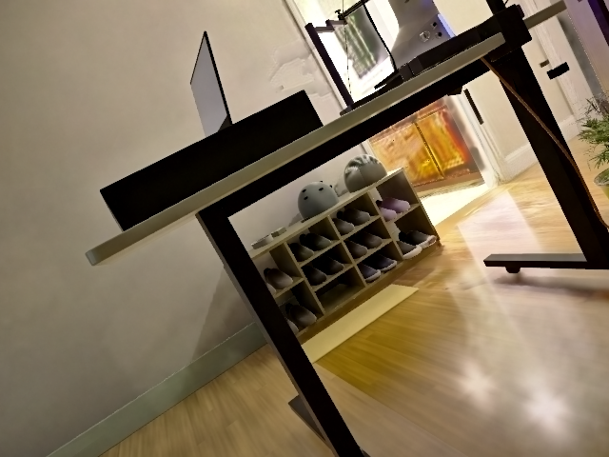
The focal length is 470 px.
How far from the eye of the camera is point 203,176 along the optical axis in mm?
896

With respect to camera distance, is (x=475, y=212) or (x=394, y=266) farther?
(x=475, y=212)

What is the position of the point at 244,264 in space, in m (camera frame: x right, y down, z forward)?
(-0.125, 0.074, 0.977)

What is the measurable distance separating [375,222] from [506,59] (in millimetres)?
1297

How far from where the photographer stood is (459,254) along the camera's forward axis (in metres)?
2.240

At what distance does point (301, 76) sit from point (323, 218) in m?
0.888

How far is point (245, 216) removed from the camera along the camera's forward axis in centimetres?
249.6

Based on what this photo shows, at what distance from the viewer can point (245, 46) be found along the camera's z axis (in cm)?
255.2

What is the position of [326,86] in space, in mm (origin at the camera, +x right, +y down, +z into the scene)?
(126, -809, 2693)

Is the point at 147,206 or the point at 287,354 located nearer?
the point at 147,206

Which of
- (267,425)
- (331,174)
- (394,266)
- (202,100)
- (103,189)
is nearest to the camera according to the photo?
(103,189)

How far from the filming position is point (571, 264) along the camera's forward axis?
56.82 inches

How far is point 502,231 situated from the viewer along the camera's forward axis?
2.224m

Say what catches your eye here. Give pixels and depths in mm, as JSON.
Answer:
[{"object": "thin flat panel", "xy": [214, 121], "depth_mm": 1269}, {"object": "striped helmet", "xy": [363, 168], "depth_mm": 2423}, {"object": "dark shoe", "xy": [317, 244], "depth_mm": 2305}, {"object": "grey-green helmet", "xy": [320, 193], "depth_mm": 2379}]

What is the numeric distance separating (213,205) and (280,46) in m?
1.911

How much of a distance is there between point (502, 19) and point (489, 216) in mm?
1651

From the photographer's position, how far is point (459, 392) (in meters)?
1.247

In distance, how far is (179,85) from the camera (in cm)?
242.4
